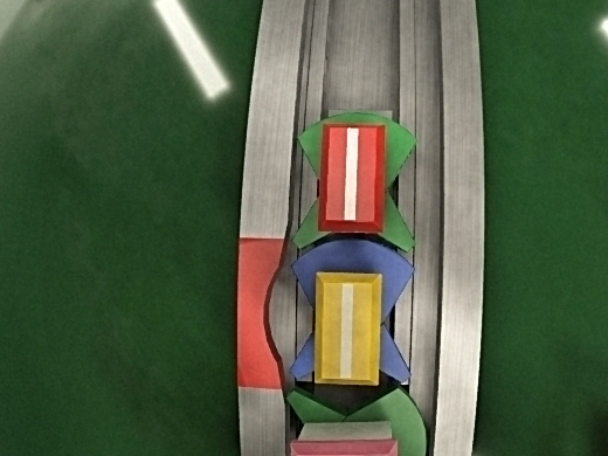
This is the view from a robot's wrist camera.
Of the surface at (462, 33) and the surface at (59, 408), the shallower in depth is the surface at (462, 33).
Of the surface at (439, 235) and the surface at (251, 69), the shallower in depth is the surface at (439, 235).
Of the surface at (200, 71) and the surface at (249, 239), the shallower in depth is the surface at (249, 239).
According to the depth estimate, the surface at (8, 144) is 198 millimeters from the camera.
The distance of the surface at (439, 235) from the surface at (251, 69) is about 107 millimeters.
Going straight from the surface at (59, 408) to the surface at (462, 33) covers 247 millimeters.
